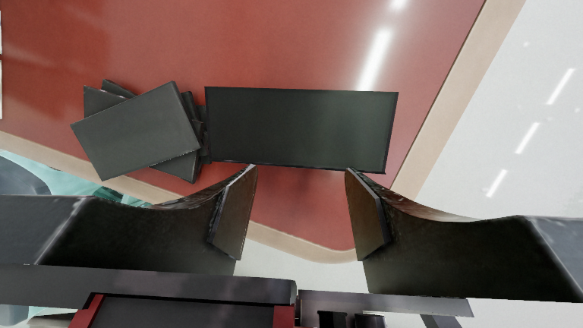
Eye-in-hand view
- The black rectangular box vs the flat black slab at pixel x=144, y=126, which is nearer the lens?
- The black rectangular box
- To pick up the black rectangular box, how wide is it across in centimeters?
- ~7.4 centimeters
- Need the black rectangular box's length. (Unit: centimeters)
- ~17.6 centimeters
